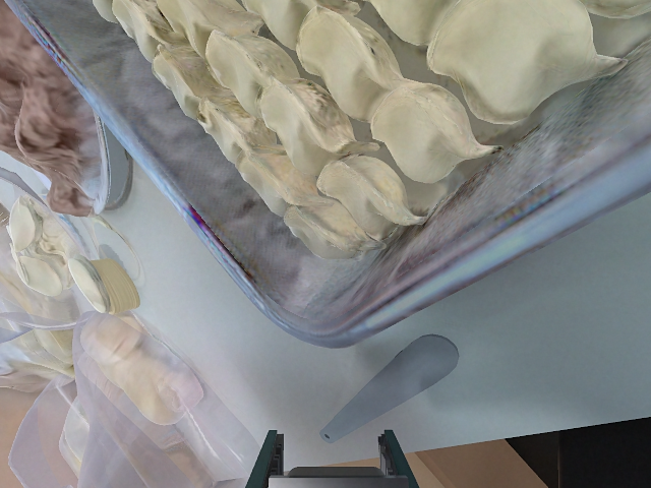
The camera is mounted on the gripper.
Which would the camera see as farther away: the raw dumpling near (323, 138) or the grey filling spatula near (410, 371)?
Looks like the grey filling spatula.
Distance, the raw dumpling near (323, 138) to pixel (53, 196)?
I get 308 mm.
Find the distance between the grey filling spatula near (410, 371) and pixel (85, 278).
Just about 361 mm.
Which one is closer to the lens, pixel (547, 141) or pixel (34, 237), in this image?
Pixel (547, 141) sits closer.
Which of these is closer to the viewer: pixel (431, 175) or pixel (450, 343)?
Closer: pixel (431, 175)
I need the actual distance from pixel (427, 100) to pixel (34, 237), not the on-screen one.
Roughly 481 mm.
